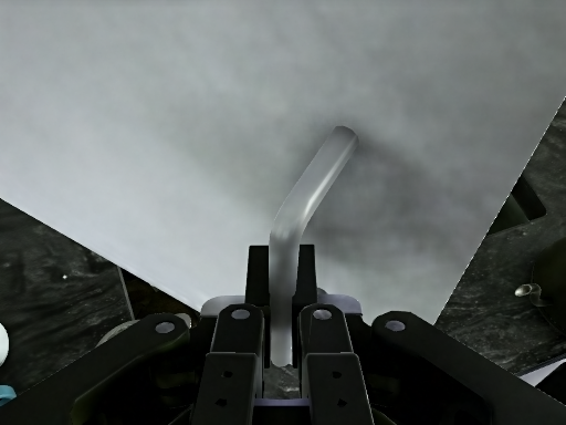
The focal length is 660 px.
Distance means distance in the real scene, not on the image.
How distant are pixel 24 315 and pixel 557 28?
83.2 centimetres

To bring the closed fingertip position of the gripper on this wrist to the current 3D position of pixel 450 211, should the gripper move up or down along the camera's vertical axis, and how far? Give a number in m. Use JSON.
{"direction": "up", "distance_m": 0.020}

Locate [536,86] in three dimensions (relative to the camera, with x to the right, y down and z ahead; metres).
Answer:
(0.048, -0.024, 0.124)

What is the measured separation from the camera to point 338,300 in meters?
0.183

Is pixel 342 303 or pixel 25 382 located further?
pixel 25 382

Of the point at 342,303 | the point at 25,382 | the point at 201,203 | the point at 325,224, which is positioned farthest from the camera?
the point at 25,382

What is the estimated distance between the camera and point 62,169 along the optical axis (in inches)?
11.64

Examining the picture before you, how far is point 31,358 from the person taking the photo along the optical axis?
808 millimetres

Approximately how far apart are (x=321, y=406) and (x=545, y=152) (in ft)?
3.089

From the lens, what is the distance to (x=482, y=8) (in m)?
0.117

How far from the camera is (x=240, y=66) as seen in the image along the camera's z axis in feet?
0.550

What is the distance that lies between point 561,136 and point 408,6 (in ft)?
3.148

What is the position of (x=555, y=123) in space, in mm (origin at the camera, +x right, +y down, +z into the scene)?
(418, -137, 1008)

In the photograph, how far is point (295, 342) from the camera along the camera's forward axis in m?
0.181

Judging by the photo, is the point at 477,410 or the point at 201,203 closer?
the point at 477,410

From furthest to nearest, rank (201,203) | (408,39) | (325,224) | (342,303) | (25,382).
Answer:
(25,382)
(201,203)
(325,224)
(342,303)
(408,39)

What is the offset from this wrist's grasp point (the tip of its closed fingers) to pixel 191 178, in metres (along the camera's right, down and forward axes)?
(-0.032, -0.032, 0.019)

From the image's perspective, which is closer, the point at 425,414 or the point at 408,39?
the point at 408,39

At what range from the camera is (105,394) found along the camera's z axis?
0.479 ft

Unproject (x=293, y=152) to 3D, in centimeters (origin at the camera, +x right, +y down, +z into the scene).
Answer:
(0.3, -1.7, 18.5)

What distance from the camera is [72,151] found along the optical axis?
27.2 centimetres

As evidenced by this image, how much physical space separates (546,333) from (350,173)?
2.451 feet

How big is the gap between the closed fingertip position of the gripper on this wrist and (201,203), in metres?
0.048

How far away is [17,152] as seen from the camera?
310 mm

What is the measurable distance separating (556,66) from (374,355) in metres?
0.080

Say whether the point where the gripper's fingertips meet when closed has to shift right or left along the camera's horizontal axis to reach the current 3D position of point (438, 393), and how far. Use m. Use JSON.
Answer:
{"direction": "right", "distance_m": 0.039}

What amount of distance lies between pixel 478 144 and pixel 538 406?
0.056 meters
